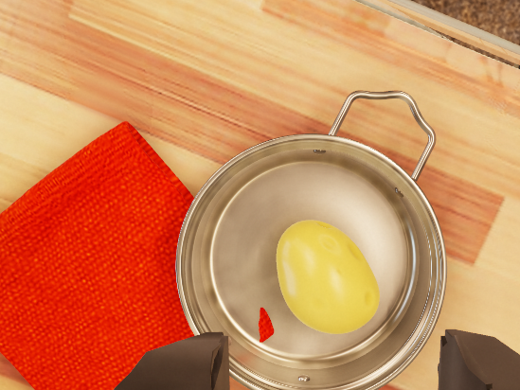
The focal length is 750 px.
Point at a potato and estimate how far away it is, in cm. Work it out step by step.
Pixel: (331, 282)
Edges: (294, 224), (353, 331)
Apparent size = sqrt((353 - 294)**2 + (331 - 224)**2) = 122 px
True size ~ 4.4 cm
Depth = focal length * true size / apparent size = 750 * 4.4 / 122 = 27.0 cm
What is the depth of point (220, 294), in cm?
29.8
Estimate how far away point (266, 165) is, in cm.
29.0
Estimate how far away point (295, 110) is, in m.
0.292
